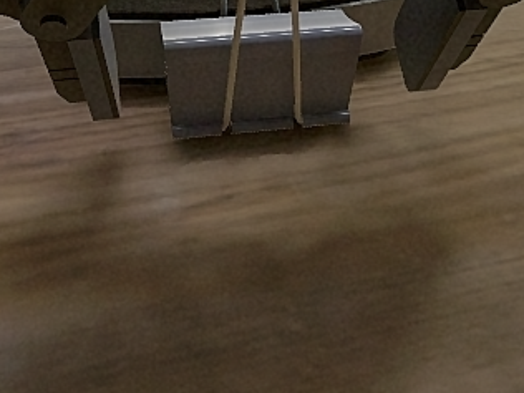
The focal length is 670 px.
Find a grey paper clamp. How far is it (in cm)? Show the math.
Position in the image: (219, 55)
Endpoints: (162, 40), (351, 20)
Span in pixels = √((351 − 162)² + (40 − 20)²) = 190 px
True span ≈ 5.1 cm
Distance = focal length × true span / span in pixels = 670 × 5.1 / 190 = 18.0 cm
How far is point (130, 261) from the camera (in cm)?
15.7
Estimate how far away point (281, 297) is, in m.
0.15
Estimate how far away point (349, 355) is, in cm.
13.9
